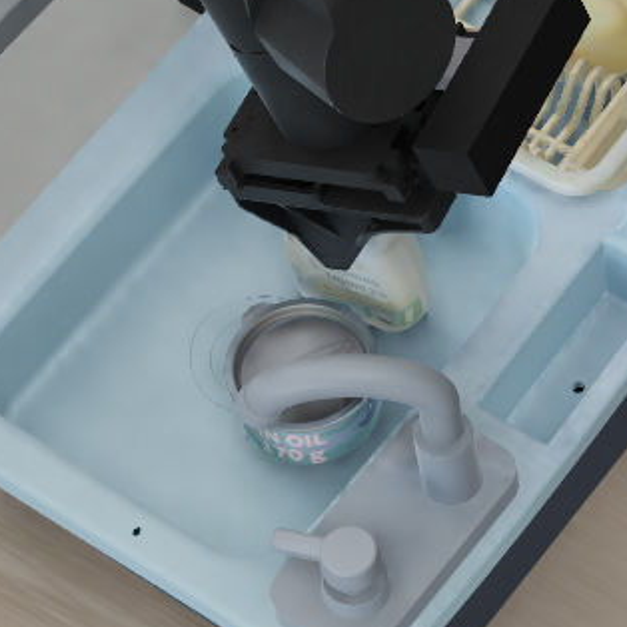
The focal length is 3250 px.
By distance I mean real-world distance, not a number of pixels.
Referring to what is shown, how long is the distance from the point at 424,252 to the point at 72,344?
16.0 centimetres

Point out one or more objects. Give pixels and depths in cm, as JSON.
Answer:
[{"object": "tuna can", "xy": [272, 442], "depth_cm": 137.1}]

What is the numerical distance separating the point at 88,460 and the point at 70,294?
73 mm

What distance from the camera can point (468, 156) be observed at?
1.197 meters

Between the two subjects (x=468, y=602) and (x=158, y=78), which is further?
(x=158, y=78)

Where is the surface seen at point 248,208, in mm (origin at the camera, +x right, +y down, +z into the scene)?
(-27, -43, 1332)

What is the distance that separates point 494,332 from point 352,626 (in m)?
0.150

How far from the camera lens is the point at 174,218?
1455mm

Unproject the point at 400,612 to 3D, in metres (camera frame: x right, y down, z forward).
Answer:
(0.034, 0.116, 1.265)

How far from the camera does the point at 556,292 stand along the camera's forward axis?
1350 millimetres

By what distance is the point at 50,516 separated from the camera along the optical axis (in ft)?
4.364

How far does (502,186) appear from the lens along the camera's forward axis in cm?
138.7

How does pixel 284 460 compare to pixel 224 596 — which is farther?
pixel 284 460

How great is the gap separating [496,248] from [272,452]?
0.444ft

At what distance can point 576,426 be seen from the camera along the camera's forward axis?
51.73 inches

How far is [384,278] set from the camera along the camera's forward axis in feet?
4.501

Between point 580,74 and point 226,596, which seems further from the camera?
point 580,74

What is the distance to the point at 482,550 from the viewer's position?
1.289 meters
